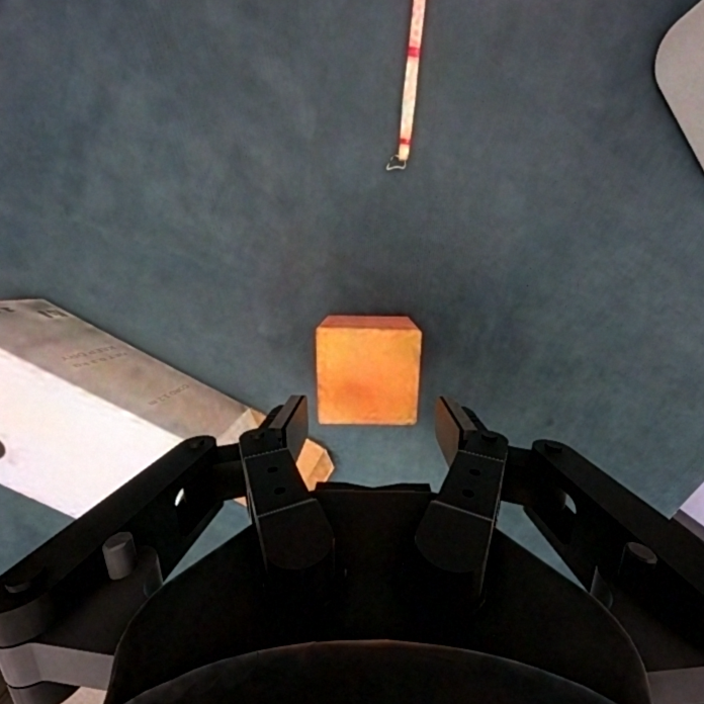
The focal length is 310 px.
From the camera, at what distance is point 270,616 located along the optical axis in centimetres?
5.0

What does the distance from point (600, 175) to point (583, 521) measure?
0.884 feet

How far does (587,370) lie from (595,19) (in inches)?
9.96

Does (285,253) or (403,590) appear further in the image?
(285,253)

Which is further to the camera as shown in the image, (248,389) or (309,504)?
(248,389)

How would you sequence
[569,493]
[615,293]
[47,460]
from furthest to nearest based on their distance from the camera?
[615,293] > [47,460] > [569,493]

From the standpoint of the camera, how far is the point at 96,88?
239mm

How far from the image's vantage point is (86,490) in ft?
0.737

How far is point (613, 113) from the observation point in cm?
22.4

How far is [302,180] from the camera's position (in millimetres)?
245

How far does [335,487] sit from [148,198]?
0.279 m

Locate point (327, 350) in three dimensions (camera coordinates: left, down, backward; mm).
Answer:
(16, 0, -205)

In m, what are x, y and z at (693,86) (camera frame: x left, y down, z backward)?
(-0.223, -0.173, -0.200)

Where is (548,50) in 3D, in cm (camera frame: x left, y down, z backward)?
(-13.8, -21.0, -21.8)

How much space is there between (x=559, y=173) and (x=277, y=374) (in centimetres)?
27.7

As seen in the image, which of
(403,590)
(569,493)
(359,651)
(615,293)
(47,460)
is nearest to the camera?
(359,651)

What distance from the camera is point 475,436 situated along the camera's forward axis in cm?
10.4

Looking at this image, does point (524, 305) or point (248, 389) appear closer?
point (524, 305)

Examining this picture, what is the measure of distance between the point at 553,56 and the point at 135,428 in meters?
0.386

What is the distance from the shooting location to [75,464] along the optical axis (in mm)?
220

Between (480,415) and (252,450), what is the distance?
23.7cm

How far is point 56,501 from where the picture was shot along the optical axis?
0.228 metres

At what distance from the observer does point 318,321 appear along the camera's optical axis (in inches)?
10.58
